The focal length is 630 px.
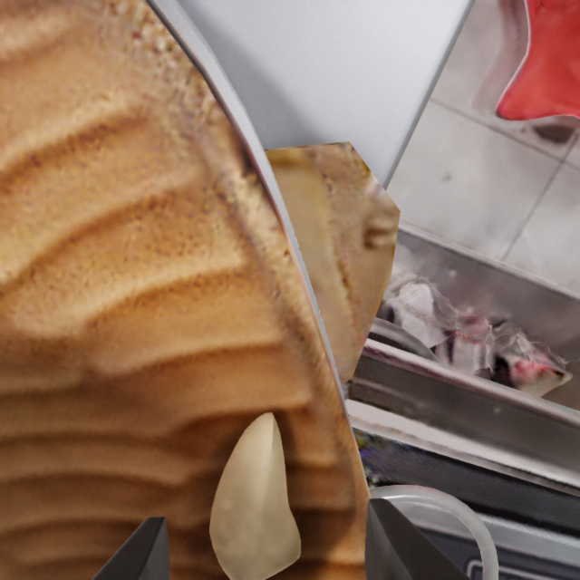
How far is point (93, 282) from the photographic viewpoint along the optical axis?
0.311ft

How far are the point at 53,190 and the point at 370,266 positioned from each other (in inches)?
6.12

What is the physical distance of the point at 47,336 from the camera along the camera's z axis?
0.10m

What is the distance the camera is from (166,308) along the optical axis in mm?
97

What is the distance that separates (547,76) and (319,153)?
2.640 ft

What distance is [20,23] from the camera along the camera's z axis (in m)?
0.08

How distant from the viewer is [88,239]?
0.09 meters

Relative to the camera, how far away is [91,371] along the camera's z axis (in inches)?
3.97

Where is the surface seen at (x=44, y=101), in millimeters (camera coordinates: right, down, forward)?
(-33, -25, 84)

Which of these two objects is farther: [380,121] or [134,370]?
[380,121]

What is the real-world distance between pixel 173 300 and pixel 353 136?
0.439 feet

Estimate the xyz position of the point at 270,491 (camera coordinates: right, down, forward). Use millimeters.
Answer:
(-3, 31, 97)

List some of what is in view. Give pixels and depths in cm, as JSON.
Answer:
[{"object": "pale garlic clove", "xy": [238, 528], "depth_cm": 9.8}]

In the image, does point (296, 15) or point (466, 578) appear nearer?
point (466, 578)

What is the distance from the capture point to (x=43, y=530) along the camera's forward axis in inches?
4.43

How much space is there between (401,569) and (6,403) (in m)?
0.07

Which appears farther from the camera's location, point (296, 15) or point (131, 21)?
point (296, 15)

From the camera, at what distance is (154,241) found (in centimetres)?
9.3
